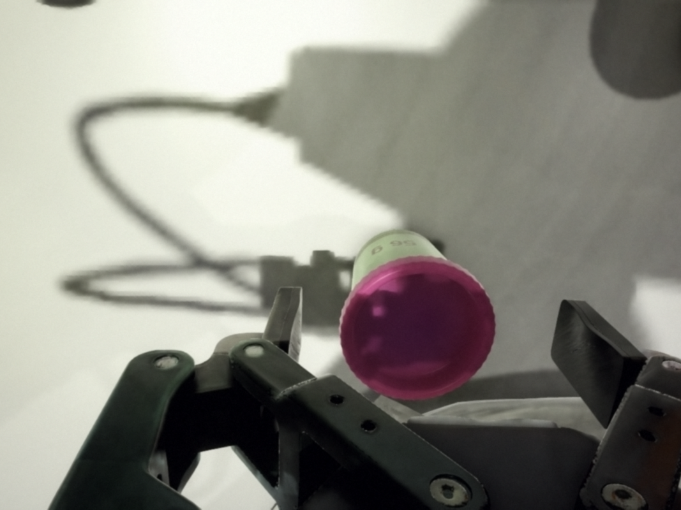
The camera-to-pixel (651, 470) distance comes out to 0.08 m.
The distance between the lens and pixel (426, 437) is 0.09 m.
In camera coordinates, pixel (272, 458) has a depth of 0.12 m.
